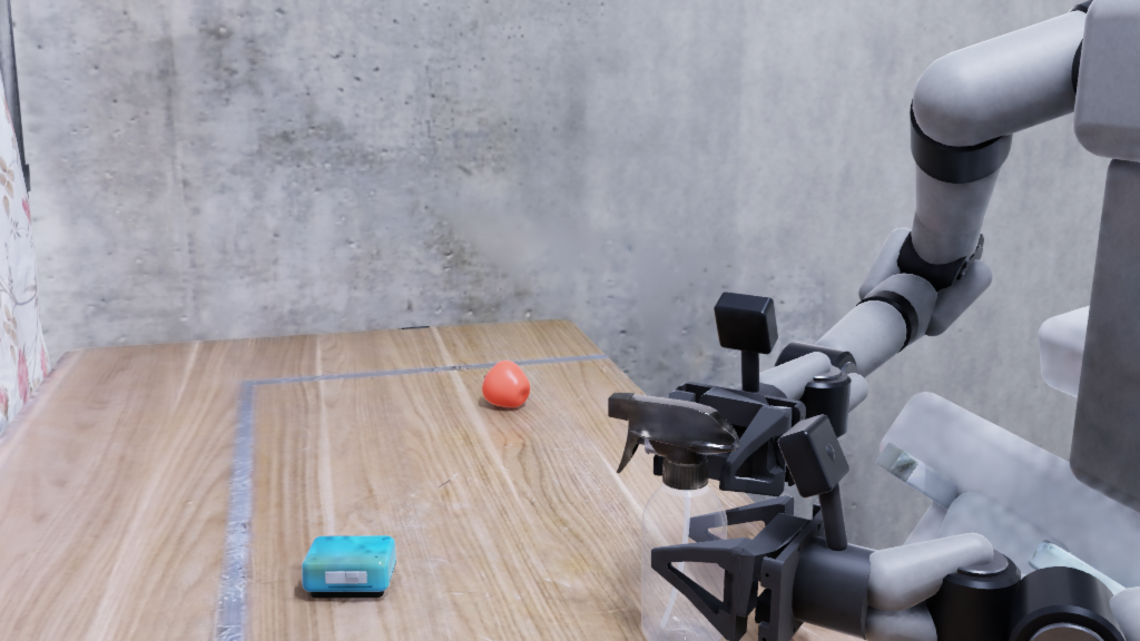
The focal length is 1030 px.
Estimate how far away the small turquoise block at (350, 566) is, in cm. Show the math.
True size: about 7.3 cm
Opposite edges: (301, 566), (395, 566)
Apparent size = 395 - 301 = 94 px
Depth = focal length * true size / apparent size = 1030 * 7.3 / 94 = 80.0 cm
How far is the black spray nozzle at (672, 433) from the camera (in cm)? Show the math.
True size: about 6.0 cm
Opposite edges: (665, 484), (677, 399)
Apparent size = sqrt((677 - 665)^2 + (484 - 399)^2) = 86 px
Depth = focal length * true size / apparent size = 1030 * 6.0 / 86 = 71.9 cm
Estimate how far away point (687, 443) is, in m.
0.700
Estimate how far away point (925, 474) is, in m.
1.115
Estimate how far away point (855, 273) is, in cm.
177.8
